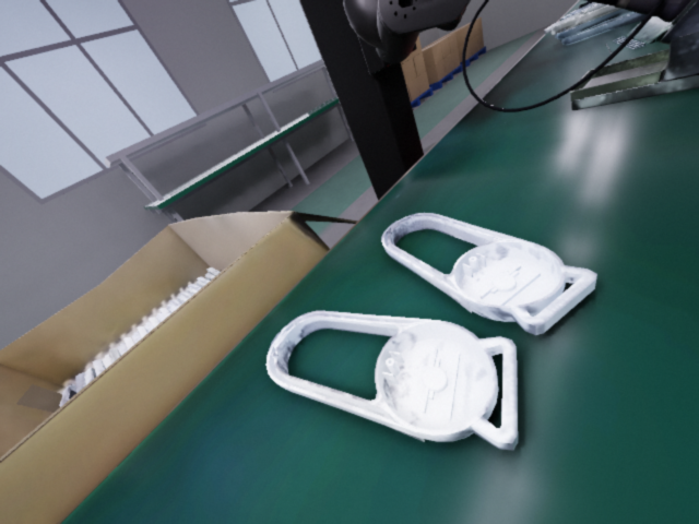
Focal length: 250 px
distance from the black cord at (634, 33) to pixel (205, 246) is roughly 35.6in
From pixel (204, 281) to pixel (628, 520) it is 33.8in.
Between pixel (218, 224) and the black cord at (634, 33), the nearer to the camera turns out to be the black cord at (634, 33).
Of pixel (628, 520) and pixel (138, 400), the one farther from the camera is pixel (138, 400).
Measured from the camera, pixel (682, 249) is 5.8in away.
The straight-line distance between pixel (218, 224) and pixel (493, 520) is 24.5in.
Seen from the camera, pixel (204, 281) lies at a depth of 30.0in.
